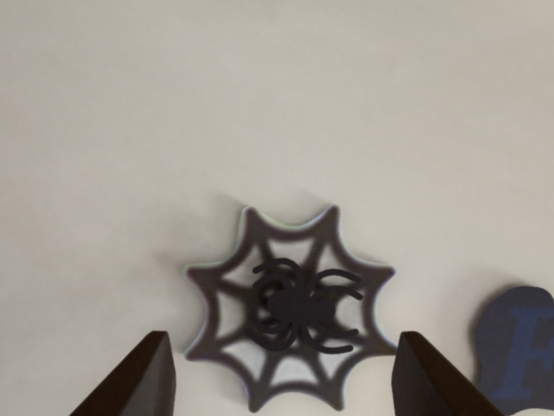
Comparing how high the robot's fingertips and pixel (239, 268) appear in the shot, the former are lower.
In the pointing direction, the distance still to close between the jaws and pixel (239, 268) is 4.9 centimeters.
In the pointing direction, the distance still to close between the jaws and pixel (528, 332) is 3.6 centimeters.
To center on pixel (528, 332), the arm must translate right.
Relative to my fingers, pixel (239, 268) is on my left.
